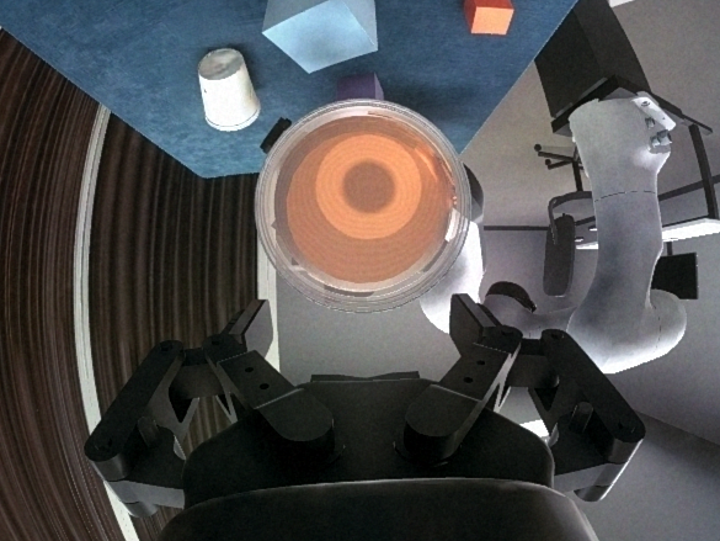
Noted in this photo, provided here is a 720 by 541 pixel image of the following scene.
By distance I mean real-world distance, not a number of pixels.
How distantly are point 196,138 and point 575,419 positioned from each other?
1.997 feet

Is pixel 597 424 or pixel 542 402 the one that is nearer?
pixel 597 424

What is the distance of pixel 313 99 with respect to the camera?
40.8 centimetres

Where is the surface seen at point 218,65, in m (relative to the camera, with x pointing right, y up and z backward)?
(-0.151, 0.219, -0.274)

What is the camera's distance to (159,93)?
1.085 feet

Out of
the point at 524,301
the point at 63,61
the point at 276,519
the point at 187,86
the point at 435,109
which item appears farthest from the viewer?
the point at 524,301

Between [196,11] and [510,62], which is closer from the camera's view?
[196,11]

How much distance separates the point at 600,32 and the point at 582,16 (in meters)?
0.037

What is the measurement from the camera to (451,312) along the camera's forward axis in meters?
0.148

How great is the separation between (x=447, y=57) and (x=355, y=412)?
0.389m

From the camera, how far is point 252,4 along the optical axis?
218 millimetres

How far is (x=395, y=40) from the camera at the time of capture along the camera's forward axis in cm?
28.7

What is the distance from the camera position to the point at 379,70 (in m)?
0.347

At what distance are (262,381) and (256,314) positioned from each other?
0.055 meters

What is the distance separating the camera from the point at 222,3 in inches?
8.16

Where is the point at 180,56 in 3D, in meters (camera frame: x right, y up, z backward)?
(-0.205, 0.245, -0.270)

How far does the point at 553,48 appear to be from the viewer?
1.243 feet
